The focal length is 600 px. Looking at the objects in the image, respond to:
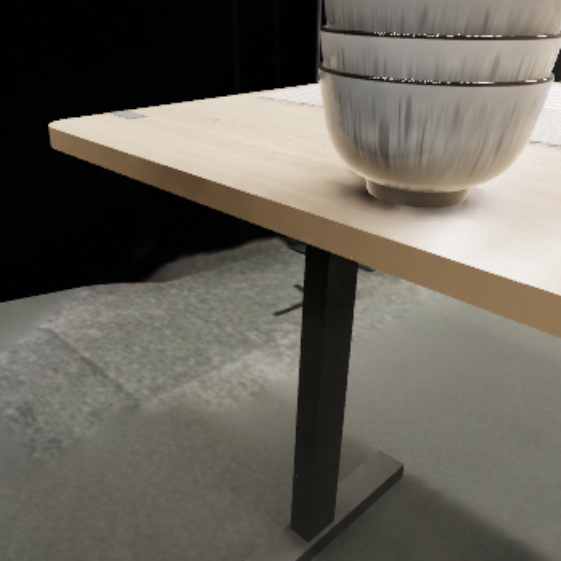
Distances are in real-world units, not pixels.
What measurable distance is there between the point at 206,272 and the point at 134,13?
0.73 m

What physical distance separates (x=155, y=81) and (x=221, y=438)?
88.9cm

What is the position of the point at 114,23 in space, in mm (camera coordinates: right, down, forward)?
(-395, -614, 1402)

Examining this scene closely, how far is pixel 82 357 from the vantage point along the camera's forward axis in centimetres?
135.9

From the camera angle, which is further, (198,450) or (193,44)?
(193,44)

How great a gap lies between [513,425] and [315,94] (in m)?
0.86

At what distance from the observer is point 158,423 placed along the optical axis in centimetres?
116.8

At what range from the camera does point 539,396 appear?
1301mm

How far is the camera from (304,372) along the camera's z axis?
0.79m

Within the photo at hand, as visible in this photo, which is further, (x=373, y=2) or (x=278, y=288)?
(x=278, y=288)

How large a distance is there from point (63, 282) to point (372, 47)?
151.6cm

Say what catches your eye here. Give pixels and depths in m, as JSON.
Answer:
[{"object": "white bowl", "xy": [389, 8], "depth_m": 0.256}]

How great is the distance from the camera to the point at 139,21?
4.646 ft

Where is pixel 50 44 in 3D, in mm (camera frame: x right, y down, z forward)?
(-520, -535, 1323)

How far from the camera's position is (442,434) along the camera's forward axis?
1176mm

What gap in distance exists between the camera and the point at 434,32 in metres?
0.25

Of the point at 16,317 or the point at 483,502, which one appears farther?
the point at 16,317

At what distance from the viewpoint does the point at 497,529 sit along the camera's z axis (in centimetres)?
97.9
